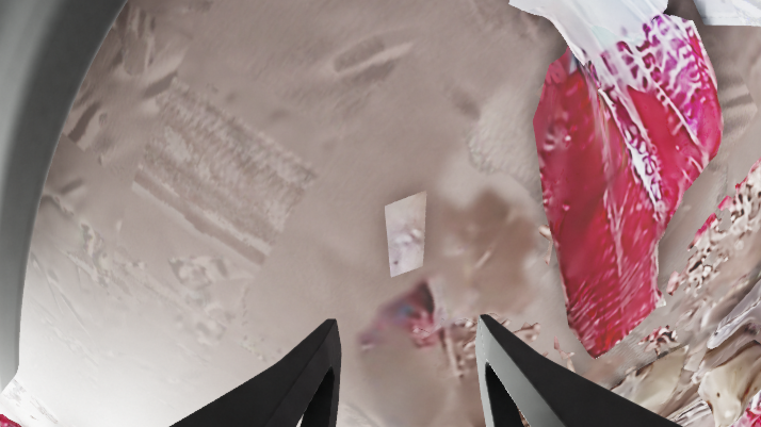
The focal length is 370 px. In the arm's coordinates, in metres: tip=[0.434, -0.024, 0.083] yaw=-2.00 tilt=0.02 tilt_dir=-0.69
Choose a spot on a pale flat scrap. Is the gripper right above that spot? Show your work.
Pale flat scrap: at (413, 228)
Going straight down, the gripper lands at: (404, 231)
Gap right in the picture ≈ 0.004 m
Gap up in the picture ≈ 0.002 m
Picture right, in the arm's axes = (cos(yaw), sin(yaw)) = (cos(-2.00), sin(-2.00)) = (-0.416, -0.909)
Picture up, in the arm's axes = (-sin(yaw), cos(yaw)) = (0.909, -0.416)
Move = gap right × picture right + gap up × picture up = 0.004 × (-0.416, -0.909) + 0.002 × (0.909, -0.416) = (0.000, -0.004) m
Target = tip + move = (0.434, -0.024) + (0.000, -0.004) = (0.434, -0.028) m
Length of the move = √(0.000² + (-0.004)²) = 0.004 m
Lined up (within 0.02 m)? 0.004 < 0.02, so yes
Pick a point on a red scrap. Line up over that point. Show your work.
Red scrap: at (626, 147)
Going straight down, the gripper lands at: (404, 231)
Gap right in the picture ≈ 0.106 m
Gap up in the picture ≈ 0.044 m
Picture right, in the arm's axes = (cos(yaw), sin(yaw)) = (cos(-2.00), sin(-2.00)) = (-0.416, -0.909)
Picture up, in the arm's axes = (-sin(yaw), cos(yaw)) = (0.909, -0.416)
Move = gap right × picture right + gap up × picture up = 0.106 × (-0.416, -0.909) + 0.044 × (0.909, -0.416) = (-0.004, -0.115) m
Target = tip + move = (0.434, -0.024) + (-0.004, -0.115) = (0.430, -0.139) m
Length of the move = √((-0.004)² + (-0.115)²) = 0.115 m
Lined up before moving (within 0.02 m)? 0.115 ≥ 0.02, so no
